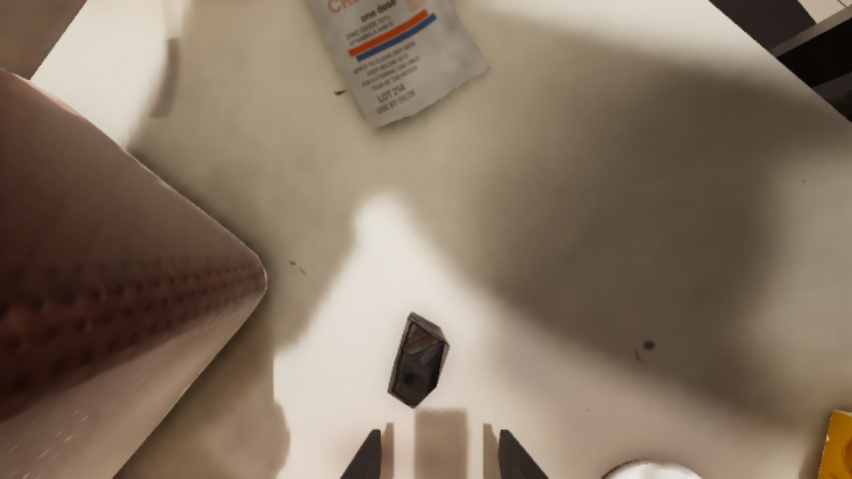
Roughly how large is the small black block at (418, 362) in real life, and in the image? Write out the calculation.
Actual size: about 4.1 cm
Edges: (405, 404), (432, 322)
Size in pixels = sqrt((432 - 405)^2 + (404 - 322)^2) = 86 px
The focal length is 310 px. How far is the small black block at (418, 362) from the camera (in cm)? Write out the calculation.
Distance = focal length * actual size / size in pixels = 310 * 4.1 / 86 = 14.8 cm
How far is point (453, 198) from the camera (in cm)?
15.1
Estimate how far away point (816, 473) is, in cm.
14.0
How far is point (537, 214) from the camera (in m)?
0.147
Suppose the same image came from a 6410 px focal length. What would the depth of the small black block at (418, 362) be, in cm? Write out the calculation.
Distance = focal length * actual size / size in pixels = 6410 * 4.1 / 86 = 305.6 cm
